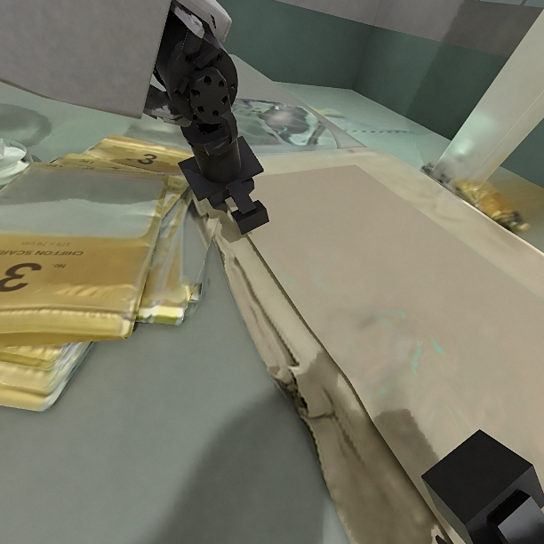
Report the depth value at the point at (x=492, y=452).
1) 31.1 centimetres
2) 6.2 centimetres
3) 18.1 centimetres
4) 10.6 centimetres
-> 4
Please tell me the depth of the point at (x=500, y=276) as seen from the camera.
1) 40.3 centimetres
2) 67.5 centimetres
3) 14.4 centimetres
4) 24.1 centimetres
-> 1
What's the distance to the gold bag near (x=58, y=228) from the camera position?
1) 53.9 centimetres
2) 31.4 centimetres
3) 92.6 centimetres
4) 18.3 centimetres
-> 2
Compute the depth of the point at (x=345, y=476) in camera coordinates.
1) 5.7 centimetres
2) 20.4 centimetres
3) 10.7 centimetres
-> 2
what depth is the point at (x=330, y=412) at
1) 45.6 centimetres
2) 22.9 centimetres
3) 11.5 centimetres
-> 2
